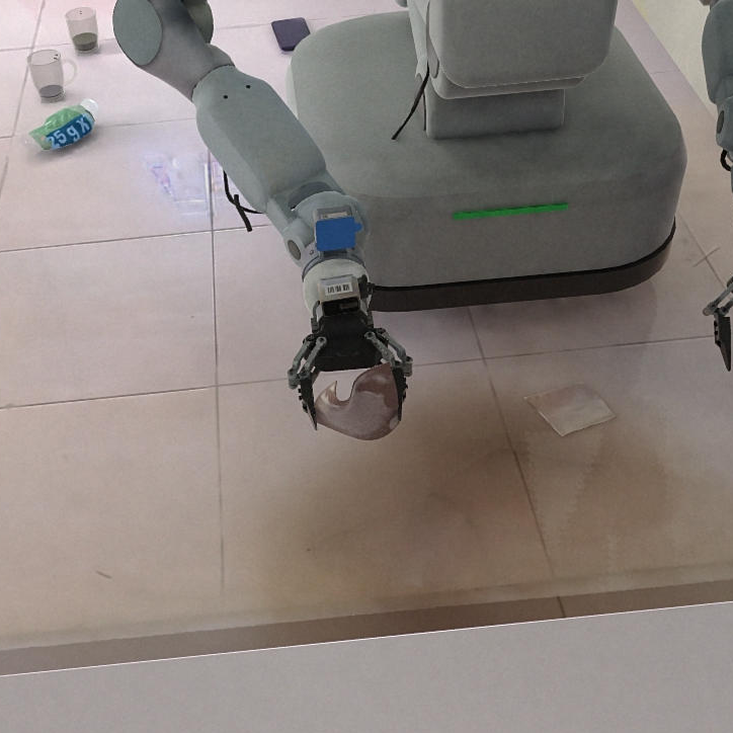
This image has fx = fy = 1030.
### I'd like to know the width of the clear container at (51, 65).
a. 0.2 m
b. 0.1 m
b

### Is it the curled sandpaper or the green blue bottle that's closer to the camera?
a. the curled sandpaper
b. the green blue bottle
a

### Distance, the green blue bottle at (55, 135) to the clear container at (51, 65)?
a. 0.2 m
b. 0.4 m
a

